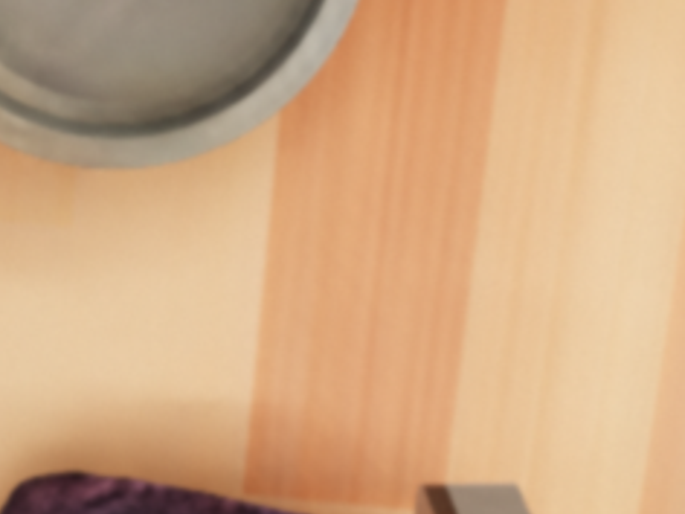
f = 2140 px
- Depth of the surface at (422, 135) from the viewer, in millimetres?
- around 312 mm
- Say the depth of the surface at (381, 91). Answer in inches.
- around 12.2 in
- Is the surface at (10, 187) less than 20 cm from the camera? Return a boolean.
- false
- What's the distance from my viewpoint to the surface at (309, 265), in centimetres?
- around 31.7 cm
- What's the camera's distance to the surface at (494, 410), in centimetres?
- around 32.3 cm
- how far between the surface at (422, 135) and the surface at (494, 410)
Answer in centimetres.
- around 4.3 cm
